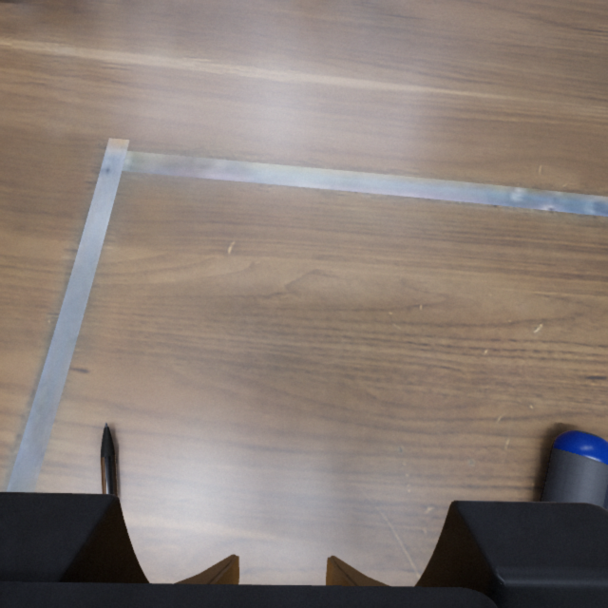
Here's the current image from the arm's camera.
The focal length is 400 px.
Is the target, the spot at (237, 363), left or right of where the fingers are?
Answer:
Left.
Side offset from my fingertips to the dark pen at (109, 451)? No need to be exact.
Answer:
Left: 11 cm.
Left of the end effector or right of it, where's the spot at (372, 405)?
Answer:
Right.
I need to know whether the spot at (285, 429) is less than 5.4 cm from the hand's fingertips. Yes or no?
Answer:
No.
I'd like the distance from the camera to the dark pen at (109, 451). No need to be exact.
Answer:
24 cm.
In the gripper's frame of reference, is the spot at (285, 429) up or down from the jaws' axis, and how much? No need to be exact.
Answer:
Down: 2 cm.
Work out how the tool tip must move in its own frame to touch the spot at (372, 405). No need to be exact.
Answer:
Right: 5 cm; down: 1 cm; forward: 12 cm.
